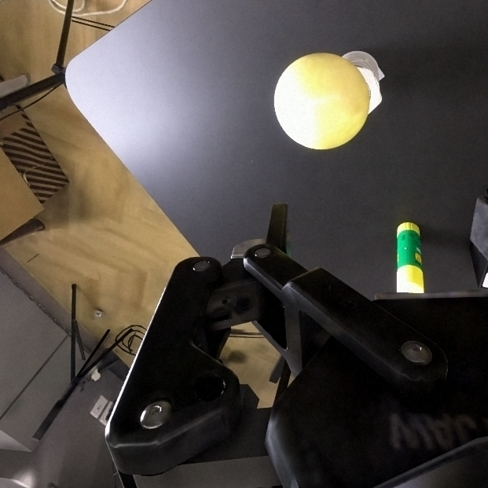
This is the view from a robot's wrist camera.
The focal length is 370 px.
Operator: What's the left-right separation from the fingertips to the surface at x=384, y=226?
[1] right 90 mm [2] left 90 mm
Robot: [1]
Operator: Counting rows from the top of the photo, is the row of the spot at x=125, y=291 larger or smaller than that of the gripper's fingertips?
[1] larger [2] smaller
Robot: [1]
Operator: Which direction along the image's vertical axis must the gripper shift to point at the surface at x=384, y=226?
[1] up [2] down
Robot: [2]
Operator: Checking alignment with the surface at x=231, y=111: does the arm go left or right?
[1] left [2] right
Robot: [1]
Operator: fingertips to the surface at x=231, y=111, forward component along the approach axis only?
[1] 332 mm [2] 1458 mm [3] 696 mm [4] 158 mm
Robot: [1]
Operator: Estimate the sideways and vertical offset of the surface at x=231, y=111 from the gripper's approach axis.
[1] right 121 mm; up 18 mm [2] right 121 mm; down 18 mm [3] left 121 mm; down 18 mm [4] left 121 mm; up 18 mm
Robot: [3]
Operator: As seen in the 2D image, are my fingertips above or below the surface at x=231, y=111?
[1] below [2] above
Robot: [1]
